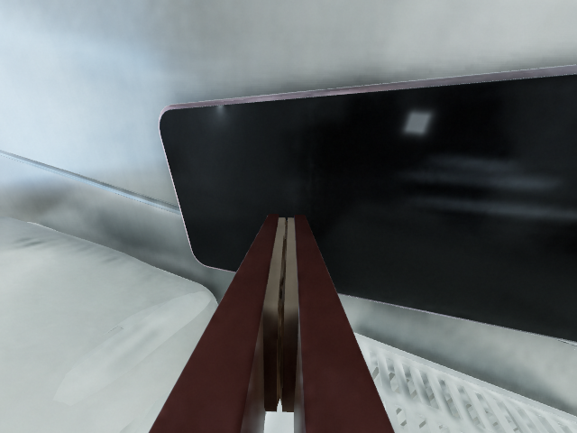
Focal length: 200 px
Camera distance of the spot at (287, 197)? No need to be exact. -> Estimated at 7 centimeters.
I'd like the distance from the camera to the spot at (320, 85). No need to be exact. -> Its depth is about 7 centimeters.
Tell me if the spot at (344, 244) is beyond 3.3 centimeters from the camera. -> Yes
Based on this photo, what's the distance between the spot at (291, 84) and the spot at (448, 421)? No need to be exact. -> My estimate is 13 centimeters.
